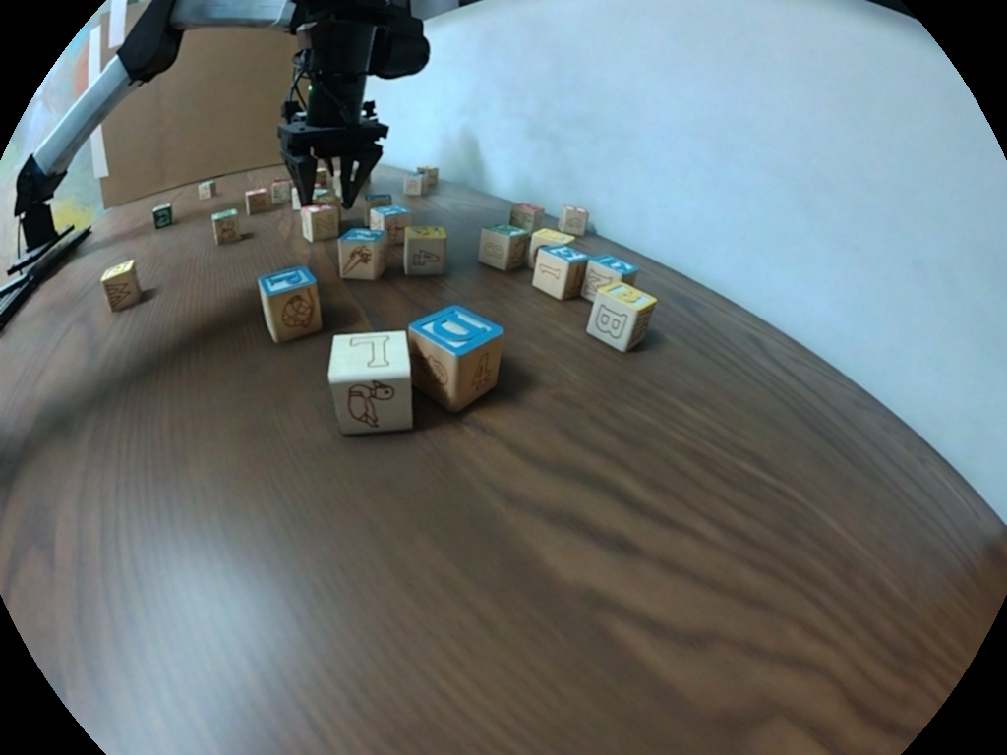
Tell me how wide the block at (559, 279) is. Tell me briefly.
Probably around 4 centimeters.
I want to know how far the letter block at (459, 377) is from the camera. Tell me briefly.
I'd estimate 15 centimeters.
